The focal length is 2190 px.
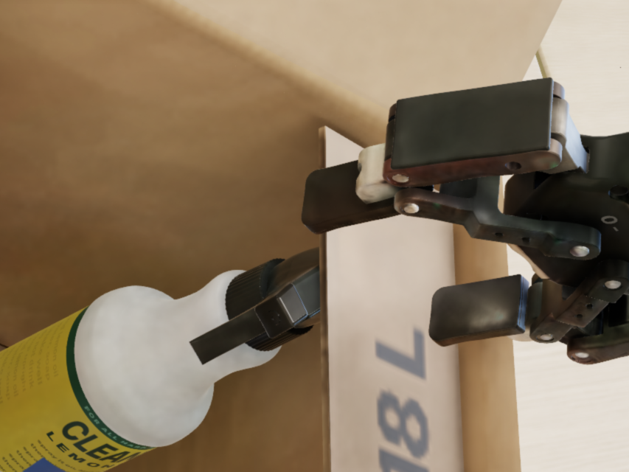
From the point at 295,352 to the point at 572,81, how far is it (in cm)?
56.1

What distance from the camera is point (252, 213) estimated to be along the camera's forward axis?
3.028ft

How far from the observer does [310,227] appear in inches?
29.09

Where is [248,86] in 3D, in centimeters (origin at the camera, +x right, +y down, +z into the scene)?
(-2.5, -5.7, 84.3)

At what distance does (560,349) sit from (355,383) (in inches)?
21.61

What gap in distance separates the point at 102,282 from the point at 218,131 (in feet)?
0.440

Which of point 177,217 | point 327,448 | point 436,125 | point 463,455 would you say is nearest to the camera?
point 436,125

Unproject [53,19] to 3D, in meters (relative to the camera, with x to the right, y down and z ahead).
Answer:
(-0.096, -0.080, 0.808)

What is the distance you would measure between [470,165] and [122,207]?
26.8cm

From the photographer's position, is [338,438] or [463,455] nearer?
[338,438]

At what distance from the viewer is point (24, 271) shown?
96.8cm

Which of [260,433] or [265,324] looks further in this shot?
[260,433]

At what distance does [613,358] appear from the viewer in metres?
0.797

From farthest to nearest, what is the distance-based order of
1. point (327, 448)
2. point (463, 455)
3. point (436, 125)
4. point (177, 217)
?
point (177, 217), point (463, 455), point (327, 448), point (436, 125)

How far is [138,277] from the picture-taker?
38.23 inches

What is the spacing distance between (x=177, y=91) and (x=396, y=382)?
14.0 centimetres

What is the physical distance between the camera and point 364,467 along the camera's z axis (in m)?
0.797

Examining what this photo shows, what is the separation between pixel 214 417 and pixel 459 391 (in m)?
0.154

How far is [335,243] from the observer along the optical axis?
82.9 cm

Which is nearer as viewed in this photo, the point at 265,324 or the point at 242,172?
the point at 265,324

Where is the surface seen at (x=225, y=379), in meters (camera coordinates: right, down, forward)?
(-0.040, 0.064, 0.979)

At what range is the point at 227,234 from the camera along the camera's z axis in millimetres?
938

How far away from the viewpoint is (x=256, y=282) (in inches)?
33.61
